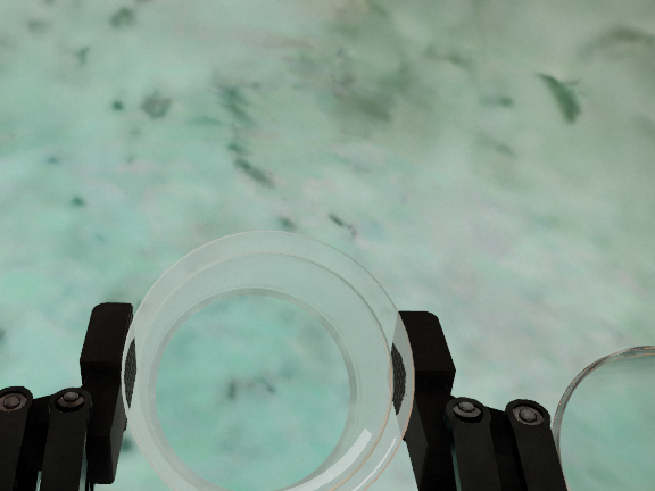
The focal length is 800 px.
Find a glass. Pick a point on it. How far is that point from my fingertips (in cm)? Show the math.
Where the fingertips would meet: pixel (263, 351), depth ≈ 16.4 cm
Glass: pixel (264, 390), depth ≈ 13.9 cm
Ahead = object depth - fingertip depth = 13.9 - 16.4 = -2.5 cm
Right of the fingertips ≈ -0.1 cm
Down from the fingertips ≈ 0.3 cm
Distance = √(ahead² + right² + down²) = √((-2.5)² + (-0.1)² + 0.3²) = 2.5 cm
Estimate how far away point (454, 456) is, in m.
0.131
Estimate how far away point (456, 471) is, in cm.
12.8
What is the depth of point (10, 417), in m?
0.136
